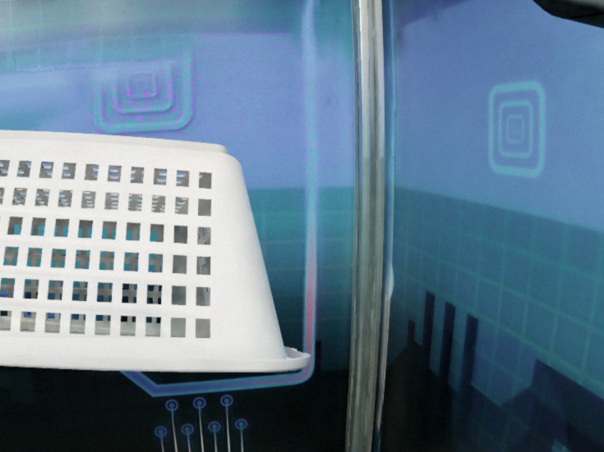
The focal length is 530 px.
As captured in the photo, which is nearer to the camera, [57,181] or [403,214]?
[57,181]

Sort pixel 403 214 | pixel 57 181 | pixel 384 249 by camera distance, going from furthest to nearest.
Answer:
pixel 384 249
pixel 403 214
pixel 57 181

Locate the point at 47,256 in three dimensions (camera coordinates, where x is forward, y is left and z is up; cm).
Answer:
(20.5, 10.6, -1.1)

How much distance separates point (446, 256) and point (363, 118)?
0.200m

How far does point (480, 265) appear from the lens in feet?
1.552

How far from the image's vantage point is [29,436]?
0.607 metres

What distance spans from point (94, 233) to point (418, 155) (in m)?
0.433

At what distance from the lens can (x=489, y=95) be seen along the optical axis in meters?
0.445

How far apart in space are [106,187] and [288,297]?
46.9cm

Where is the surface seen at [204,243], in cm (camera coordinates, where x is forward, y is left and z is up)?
(39.4, 7.3, -1.3)

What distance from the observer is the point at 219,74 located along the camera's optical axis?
619mm

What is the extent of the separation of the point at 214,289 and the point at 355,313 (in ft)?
1.572

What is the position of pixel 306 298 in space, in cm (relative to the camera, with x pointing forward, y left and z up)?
(68.4, -0.7, -9.3)

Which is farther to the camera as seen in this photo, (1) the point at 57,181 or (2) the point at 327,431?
(2) the point at 327,431

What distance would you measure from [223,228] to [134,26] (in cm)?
45.3

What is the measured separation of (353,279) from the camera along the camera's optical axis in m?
0.682

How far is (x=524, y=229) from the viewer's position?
16.08 inches

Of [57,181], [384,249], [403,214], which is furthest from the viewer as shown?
[384,249]

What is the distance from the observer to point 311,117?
0.654 m

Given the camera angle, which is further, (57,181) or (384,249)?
(384,249)

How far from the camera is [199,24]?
1.986 ft

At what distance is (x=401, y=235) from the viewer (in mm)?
635

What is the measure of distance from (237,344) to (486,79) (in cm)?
34.8
